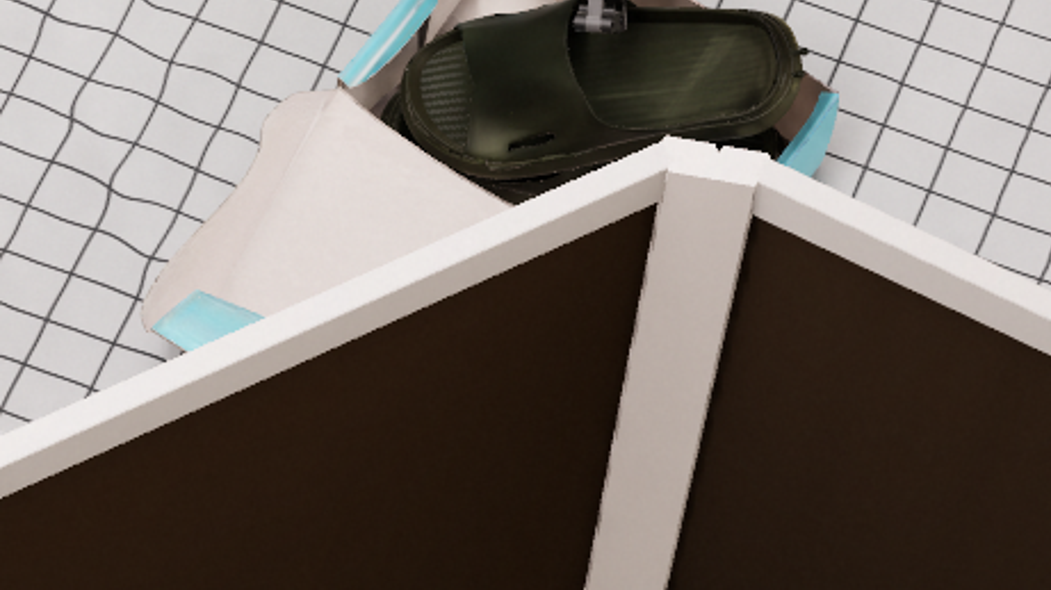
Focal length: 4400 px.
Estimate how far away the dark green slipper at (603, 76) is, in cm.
305.5
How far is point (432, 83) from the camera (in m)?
3.033
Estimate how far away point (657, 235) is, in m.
2.010
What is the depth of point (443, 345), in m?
2.003
